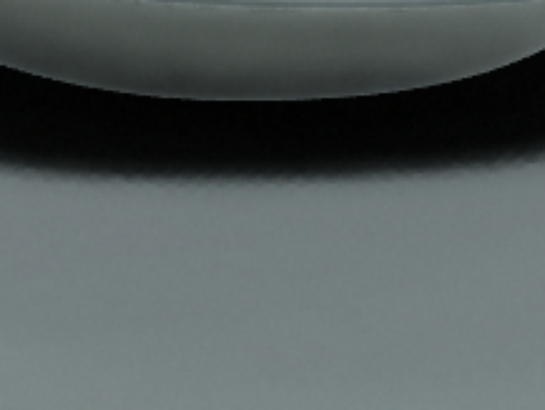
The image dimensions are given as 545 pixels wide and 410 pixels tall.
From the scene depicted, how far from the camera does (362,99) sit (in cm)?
62.5

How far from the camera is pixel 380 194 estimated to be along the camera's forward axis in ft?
1.92

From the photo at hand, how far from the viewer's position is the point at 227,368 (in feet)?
1.70

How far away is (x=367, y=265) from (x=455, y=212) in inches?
1.19

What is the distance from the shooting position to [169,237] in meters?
0.56

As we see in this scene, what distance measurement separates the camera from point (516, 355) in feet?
1.75

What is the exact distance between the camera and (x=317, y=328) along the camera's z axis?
1.750ft

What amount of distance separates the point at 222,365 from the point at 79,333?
23 millimetres

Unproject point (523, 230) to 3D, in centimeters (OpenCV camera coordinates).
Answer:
(4.3, 0.4, 57.8)

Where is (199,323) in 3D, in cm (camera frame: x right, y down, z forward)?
(-1.1, 1.8, 53.0)

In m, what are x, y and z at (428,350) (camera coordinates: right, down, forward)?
(0.024, 0.023, 0.530)

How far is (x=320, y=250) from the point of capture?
56.1 centimetres

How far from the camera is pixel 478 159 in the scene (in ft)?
1.99

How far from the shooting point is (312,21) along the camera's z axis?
579 millimetres
